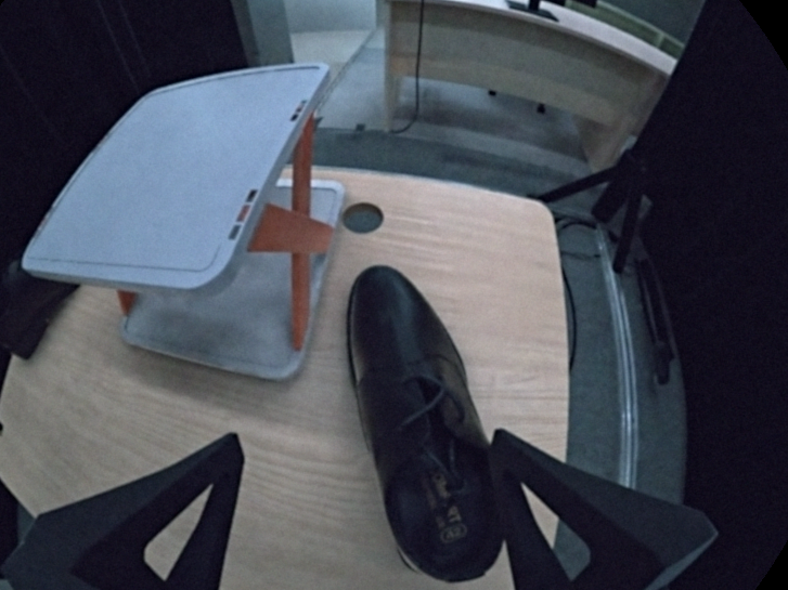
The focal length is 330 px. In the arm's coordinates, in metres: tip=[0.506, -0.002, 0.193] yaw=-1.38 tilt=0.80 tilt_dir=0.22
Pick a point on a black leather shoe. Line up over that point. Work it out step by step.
Black leather shoe: pixel (454, 541)
Spot straight below the gripper: (371, 452)
Error right in the picture ≈ 0.062 m
Error up in the picture ≈ -0.077 m
Picture right, in the arm's axes = (cos(yaw), sin(yaw)) = (cos(-1.38), sin(-1.38)) = (0.190, -0.982)
Picture up, in the arm's axes = (-sin(yaw), cos(yaw)) = (0.982, 0.190)
Move = error right * picture right + error up * picture up = 0.062 * (0.190, -0.982) + (-0.077) * (0.982, 0.190) = (-0.064, -0.076) m
Goal = tip + move = (0.506, -0.002) + (-0.064, -0.076) = (0.442, -0.078) m
Length of the move = sqrt((-0.064)^2 + (-0.076)^2) = 0.099 m
Lined up before the move (within 0.02 m)? 0.099 >= 0.02, so no
